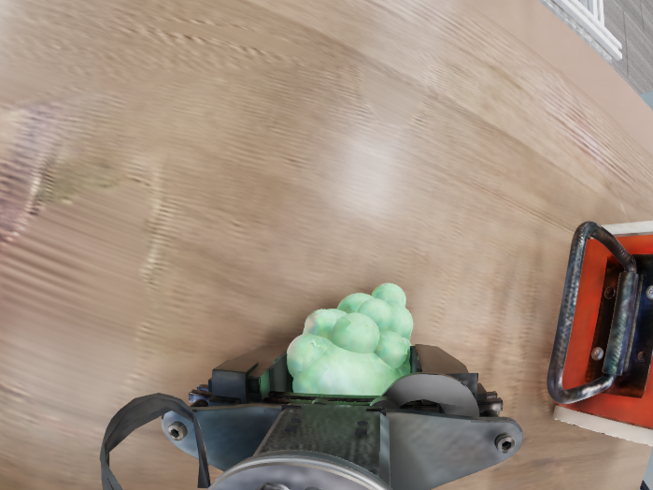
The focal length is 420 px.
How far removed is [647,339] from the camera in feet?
0.607

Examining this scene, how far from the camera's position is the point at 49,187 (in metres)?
0.142

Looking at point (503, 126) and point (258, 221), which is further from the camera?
point (503, 126)

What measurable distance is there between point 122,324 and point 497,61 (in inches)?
9.74

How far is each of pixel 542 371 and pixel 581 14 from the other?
0.299 metres

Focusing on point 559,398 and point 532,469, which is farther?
point 532,469

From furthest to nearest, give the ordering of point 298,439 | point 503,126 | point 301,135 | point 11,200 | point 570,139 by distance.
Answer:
point 570,139 > point 503,126 > point 301,135 > point 11,200 > point 298,439

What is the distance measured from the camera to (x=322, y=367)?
144 millimetres

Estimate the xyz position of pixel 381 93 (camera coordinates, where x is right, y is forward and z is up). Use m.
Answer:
(0.026, 0.196, 0.074)

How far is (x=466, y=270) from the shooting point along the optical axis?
0.212 meters

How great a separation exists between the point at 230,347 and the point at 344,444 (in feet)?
0.313

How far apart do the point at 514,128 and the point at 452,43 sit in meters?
0.064

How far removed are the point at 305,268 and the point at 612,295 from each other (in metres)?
0.190

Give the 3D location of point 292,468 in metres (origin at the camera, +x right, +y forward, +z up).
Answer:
(-0.006, 0.060, -0.035)

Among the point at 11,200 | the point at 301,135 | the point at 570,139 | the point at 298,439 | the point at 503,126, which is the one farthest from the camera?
the point at 570,139

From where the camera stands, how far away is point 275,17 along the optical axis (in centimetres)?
17.6

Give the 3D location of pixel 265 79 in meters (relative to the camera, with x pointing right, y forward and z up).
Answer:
(-0.028, 0.175, 0.072)

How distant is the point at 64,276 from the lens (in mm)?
144

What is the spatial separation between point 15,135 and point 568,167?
314 mm

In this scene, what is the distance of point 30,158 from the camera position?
0.138m

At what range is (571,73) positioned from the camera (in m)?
0.256

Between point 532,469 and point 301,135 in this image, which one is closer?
point 301,135

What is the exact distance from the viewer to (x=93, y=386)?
14.6cm
